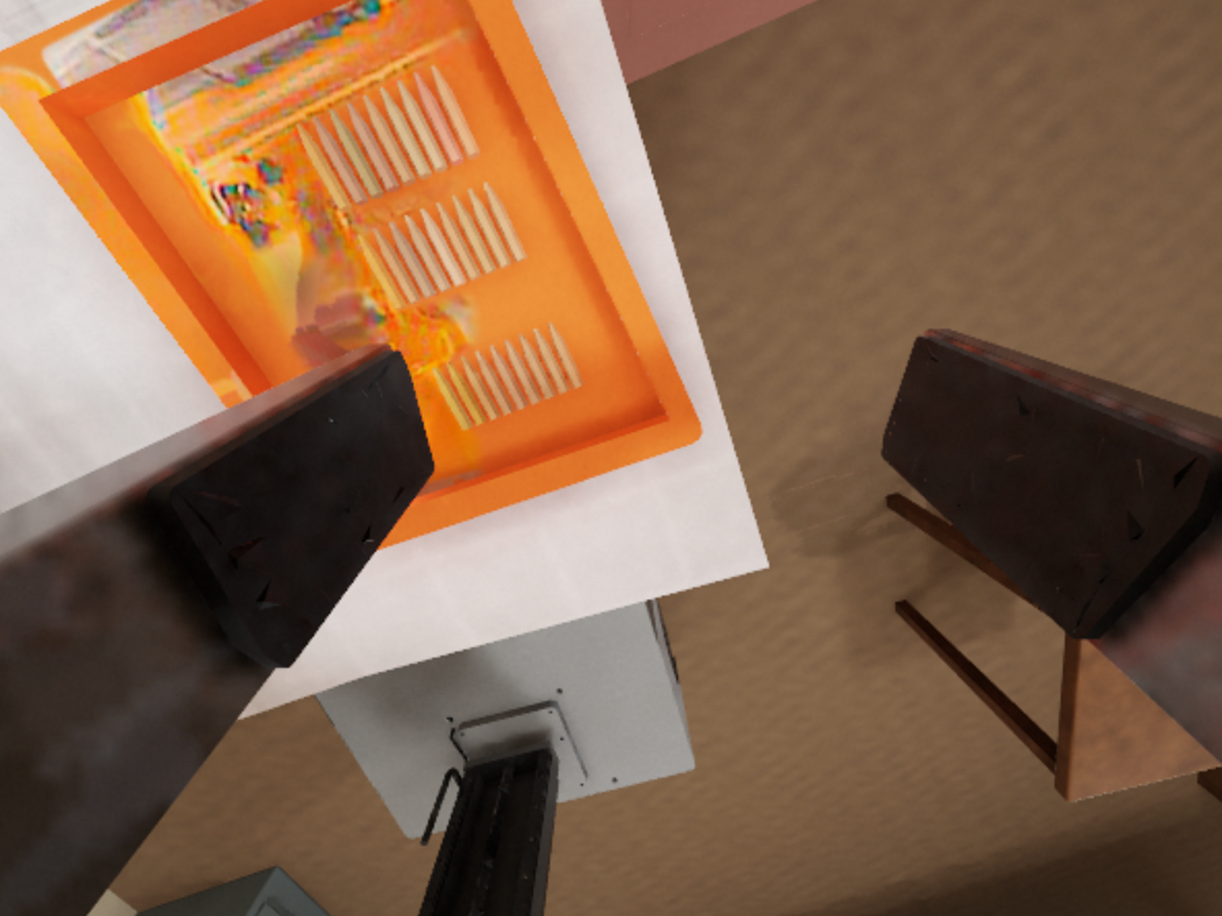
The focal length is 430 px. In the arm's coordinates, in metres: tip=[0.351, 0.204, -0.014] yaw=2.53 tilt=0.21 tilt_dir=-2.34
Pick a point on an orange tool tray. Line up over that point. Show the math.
Orange tool tray: pixel (129, 123)
Spot straight below the gripper: (641, 372)
Gap right in the image ≈ -0.126 m
Gap up in the image ≈ 0.064 m
Image right, in the arm's axes = (cos(yaw), sin(yaw)) = (cos(2.53), sin(2.53)) = (-0.819, 0.574)
Image up, in the arm's axes = (-sin(yaw), cos(yaw)) = (-0.574, -0.819)
Move = gap right · image right + gap up · image up = -0.126 · (-0.819, 0.574) + 0.064 · (-0.574, -0.819) = (0.066, -0.125) m
Target = tip + move = (0.351, 0.204) + (0.066, -0.125) = (0.417, 0.079) m
Distance to move = √(0.066² + (-0.125)²) = 0.141 m
Lined up to begin with (within 0.02 m)? 0.141 ≥ 0.02, so no
